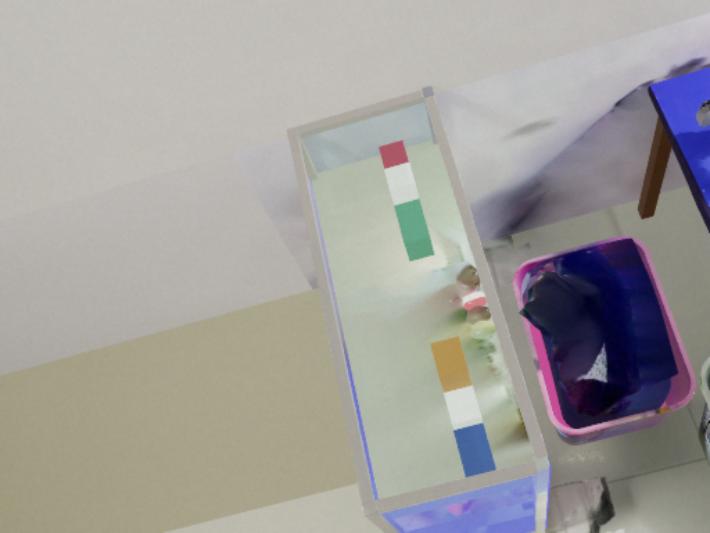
Operator: What is the depth value of the dark clothes at (616,304)?
Robot: 2.48 m
Operator: Give me the depth of the spot at (566,274).
Robot: 2.59 m
Operator: If you measured straight from the spot at (626,394) to the dark clothes at (616,304) with a ruler, what would you get?
Robot: 0.27 m
Operator: Could you estimate how far the spot at (541,263) is from the camera?
Robot: 2.69 m
Operator: Camera distance of the spot at (572,437)?
Robot: 2.58 m
Operator: From the spot at (628,374), how far is the spot at (566,274)?
Robot: 0.36 m
Operator: Find the depth of the spot at (626,394).
Robot: 2.46 m
